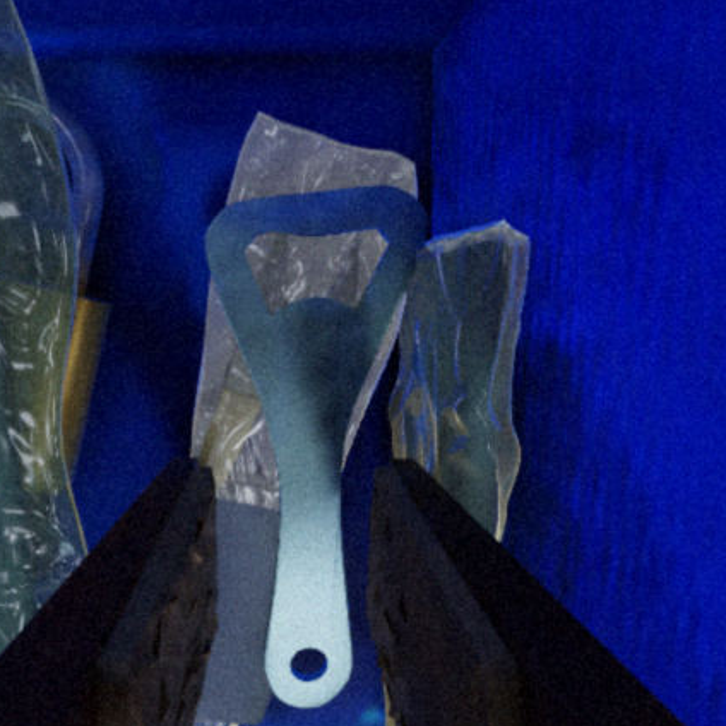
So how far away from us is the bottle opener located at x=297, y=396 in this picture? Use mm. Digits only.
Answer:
83
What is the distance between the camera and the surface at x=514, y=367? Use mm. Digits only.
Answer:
71
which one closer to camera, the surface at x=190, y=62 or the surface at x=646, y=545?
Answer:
surface at x=646, y=545
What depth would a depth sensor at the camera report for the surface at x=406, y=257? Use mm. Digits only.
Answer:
85
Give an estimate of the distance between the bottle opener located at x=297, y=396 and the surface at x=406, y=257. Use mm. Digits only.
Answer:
27
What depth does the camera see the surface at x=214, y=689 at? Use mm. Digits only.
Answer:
87
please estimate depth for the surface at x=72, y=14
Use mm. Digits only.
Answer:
69
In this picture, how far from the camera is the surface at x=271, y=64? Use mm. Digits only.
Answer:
87
